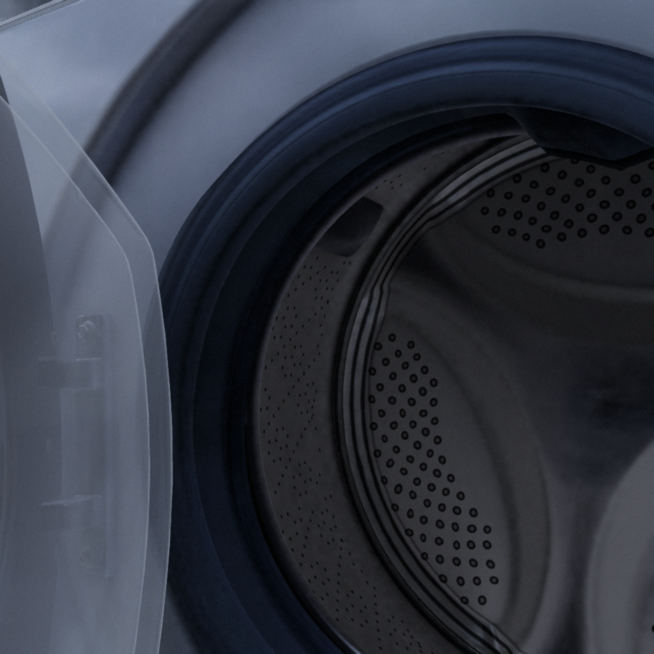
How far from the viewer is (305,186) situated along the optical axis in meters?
0.412

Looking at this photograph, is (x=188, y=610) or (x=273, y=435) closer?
(x=188, y=610)

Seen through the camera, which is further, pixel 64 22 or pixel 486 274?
pixel 486 274

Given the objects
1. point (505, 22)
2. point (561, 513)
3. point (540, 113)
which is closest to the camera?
point (505, 22)

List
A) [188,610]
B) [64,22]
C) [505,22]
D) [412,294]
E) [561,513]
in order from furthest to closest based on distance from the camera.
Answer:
[412,294]
[561,513]
[64,22]
[188,610]
[505,22]

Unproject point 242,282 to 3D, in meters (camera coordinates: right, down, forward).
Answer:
(-0.048, -0.025, 0.429)

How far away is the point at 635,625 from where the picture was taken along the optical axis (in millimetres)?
626

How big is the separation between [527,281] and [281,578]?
1.199ft

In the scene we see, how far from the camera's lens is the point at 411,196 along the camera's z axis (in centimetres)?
73.2

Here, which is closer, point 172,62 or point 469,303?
point 172,62

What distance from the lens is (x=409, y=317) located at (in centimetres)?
74.4

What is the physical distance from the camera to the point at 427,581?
717 millimetres

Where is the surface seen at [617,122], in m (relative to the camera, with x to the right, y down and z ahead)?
(0.111, -0.078, 0.288)

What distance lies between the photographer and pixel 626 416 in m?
0.592

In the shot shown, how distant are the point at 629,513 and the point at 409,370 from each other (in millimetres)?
239

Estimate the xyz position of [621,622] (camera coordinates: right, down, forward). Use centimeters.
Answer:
(24.3, 24.4, 62.3)

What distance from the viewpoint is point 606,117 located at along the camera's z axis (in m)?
0.290

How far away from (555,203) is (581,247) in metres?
0.049

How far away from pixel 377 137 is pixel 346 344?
39.4cm

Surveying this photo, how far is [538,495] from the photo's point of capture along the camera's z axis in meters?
0.640

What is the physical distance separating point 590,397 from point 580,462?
5.3 cm

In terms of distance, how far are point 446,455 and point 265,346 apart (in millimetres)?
309

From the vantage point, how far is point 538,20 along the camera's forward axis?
0.307 meters
